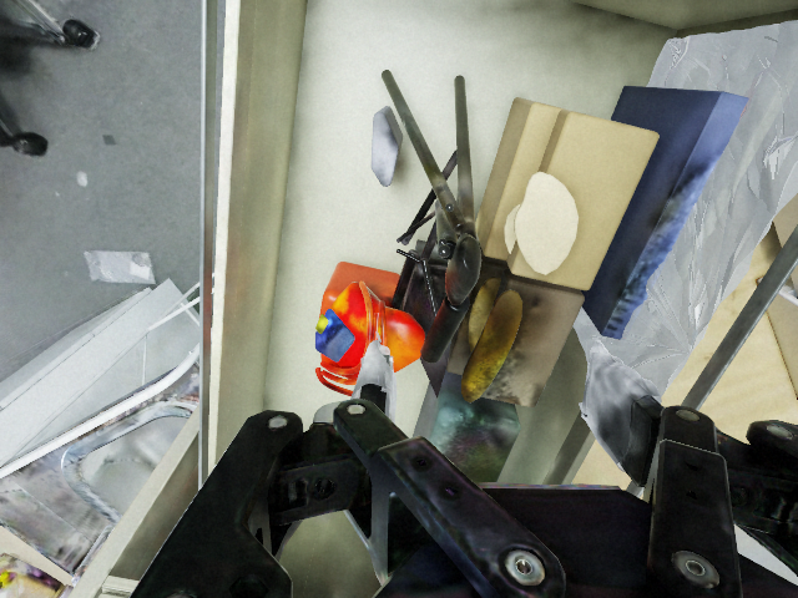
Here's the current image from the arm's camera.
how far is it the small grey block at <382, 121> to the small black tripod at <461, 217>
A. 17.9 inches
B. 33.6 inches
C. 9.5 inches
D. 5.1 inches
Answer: D
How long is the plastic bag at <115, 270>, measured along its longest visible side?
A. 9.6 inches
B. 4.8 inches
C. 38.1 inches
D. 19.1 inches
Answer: A
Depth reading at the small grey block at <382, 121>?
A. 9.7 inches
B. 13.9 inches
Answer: B
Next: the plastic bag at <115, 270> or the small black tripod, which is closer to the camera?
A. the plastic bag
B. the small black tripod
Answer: B
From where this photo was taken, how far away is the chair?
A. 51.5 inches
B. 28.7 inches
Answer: A
